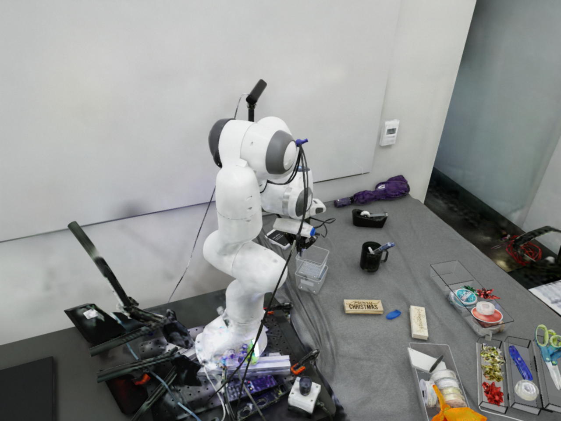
From the camera's point of view, is the clear container seen at column 309, row 259 more than 3 m away? (Y/N)
N
I wonder if the gold gift bow seen at column 491, row 375 is further away from the camera than the surface at column 125, row 182. (Y/N)
N
From the camera, how far is the surface at column 32, row 384, in metres? Digits only.
1.31
How far back from the lens is the purple umbrella seen at column 366, row 196, in metres? Digits only.
2.19
The chair seen at column 548, row 272 or the surface at column 10, row 351, which one's closer?
surface at column 10, row 351
For this photo, is the surface at column 206, row 194 or the surface at column 201, row 356 closer to the camera?
surface at column 201, row 356
